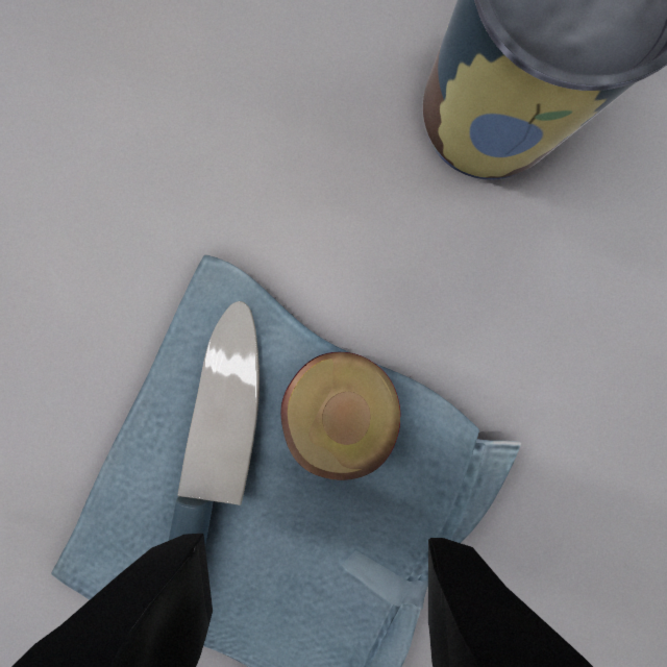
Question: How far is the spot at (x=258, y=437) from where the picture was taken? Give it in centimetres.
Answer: 12.9 cm.

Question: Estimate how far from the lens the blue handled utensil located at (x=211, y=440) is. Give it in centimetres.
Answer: 12.2 cm.

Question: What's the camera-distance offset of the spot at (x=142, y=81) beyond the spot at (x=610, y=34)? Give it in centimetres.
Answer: 4.8 cm.

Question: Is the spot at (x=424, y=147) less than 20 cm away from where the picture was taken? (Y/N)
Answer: Y.

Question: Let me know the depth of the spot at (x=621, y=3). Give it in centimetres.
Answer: 8.6 cm.

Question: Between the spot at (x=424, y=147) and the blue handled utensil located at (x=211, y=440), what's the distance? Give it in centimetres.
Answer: 15.7 cm.

